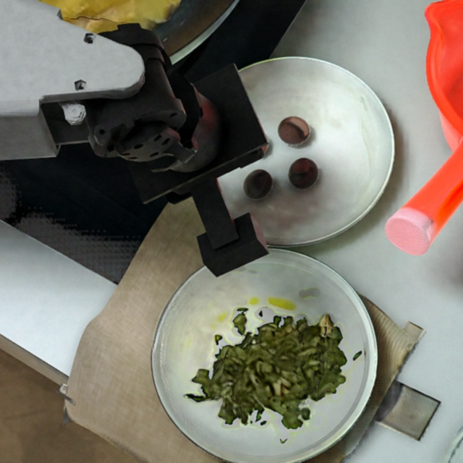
A gripper closing on the grape at 296,129 needs an opening of about 2.8 cm.
